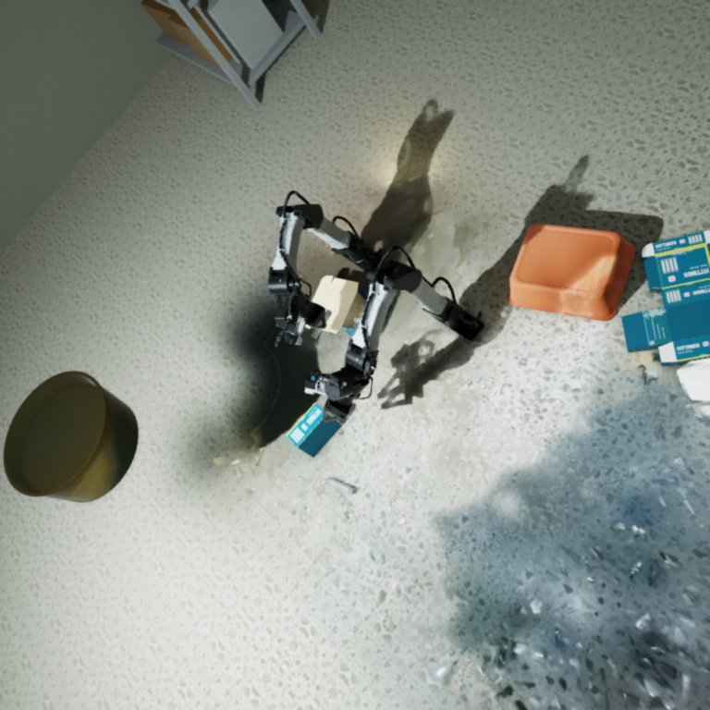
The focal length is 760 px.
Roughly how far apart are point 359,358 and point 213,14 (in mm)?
1677

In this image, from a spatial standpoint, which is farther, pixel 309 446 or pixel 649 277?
pixel 309 446

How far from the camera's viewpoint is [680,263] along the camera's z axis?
211.0 centimetres

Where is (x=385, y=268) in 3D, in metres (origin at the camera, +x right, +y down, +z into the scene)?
(0.083, -0.232, 2.034)

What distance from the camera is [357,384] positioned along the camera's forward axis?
2.065m

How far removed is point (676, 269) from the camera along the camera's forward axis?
210.9 cm

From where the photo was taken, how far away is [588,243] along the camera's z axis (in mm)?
2179

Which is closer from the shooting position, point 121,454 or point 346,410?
point 346,410

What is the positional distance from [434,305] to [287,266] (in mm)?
442

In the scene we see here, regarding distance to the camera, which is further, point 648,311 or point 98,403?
point 98,403

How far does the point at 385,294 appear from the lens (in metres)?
2.001

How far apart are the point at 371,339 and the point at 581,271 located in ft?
2.101

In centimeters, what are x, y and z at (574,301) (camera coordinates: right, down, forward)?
(62.4, -15.1, 215.7)

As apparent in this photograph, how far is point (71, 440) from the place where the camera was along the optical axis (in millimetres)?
2676

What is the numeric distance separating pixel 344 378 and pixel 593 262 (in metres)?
0.784

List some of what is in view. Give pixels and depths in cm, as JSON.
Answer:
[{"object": "blue cardboard box", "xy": [309, 436], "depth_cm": 231.7}]

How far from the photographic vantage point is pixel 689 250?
83.26 inches

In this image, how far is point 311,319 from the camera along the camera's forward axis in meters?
2.309
